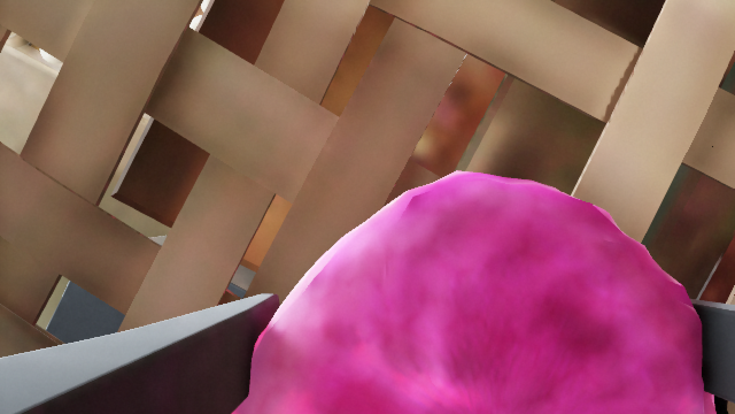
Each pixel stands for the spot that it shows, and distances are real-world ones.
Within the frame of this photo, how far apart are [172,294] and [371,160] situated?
4.8 cm

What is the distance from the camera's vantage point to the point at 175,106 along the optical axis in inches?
4.09

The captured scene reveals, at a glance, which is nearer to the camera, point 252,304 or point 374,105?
point 252,304

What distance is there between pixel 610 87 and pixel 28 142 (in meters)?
0.119

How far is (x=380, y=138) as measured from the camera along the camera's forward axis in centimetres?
10.1

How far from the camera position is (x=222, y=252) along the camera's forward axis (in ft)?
0.336

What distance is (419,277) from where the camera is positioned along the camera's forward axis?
0.186 ft

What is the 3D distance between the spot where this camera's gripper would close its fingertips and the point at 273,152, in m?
0.050

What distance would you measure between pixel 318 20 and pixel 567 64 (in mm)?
50

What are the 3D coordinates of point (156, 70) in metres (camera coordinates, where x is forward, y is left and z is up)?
(0.103, 0.043, 0.028)

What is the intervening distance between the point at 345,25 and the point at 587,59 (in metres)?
0.048

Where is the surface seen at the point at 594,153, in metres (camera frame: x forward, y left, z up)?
(0.098, -0.044, 0.010)

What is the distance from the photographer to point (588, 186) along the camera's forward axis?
9.9 cm

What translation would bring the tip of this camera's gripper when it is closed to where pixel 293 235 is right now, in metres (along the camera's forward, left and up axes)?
(0.025, 0.028, 0.014)

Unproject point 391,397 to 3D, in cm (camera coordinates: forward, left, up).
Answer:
(5.6, -0.3, -2.1)

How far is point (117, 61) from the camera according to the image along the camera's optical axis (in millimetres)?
104

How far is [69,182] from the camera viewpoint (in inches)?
4.15

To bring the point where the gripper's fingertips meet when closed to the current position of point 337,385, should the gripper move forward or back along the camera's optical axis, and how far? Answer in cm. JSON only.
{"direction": "back", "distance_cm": 2.1}

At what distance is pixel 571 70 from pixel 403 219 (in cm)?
6.2

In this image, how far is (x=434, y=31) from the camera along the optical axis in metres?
0.100

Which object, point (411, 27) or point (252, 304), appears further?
point (411, 27)

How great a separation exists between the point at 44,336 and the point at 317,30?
0.269 ft

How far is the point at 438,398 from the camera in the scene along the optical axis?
0.186 ft

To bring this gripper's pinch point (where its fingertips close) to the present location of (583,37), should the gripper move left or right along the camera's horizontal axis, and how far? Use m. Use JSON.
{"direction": "right", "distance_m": 0.029}
